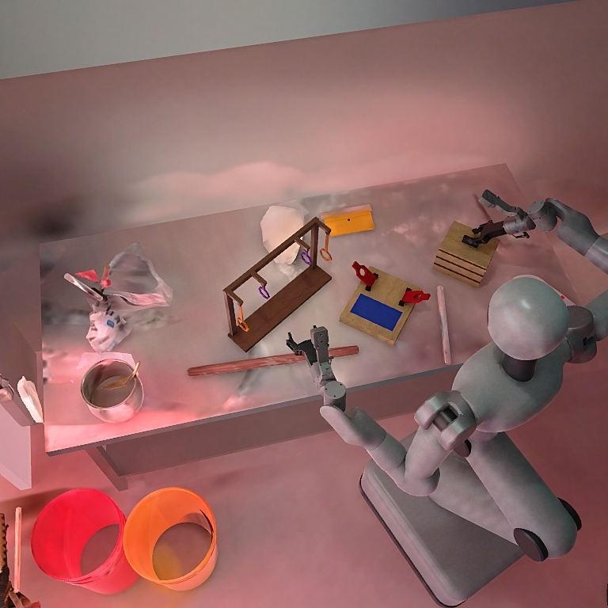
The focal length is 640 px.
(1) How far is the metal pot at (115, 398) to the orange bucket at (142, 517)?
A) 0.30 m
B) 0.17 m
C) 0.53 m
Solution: C
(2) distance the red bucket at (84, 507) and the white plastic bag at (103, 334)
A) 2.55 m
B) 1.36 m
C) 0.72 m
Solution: C
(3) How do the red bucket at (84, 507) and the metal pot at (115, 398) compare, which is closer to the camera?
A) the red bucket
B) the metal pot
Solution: B
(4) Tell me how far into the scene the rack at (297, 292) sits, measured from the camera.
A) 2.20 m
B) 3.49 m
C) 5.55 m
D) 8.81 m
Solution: A
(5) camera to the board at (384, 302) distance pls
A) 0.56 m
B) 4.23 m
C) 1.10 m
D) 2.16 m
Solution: D
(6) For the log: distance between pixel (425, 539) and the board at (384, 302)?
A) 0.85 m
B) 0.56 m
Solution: A
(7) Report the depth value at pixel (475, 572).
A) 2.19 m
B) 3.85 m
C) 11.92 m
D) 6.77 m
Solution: A
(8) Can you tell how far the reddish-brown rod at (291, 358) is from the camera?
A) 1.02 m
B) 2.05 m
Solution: B
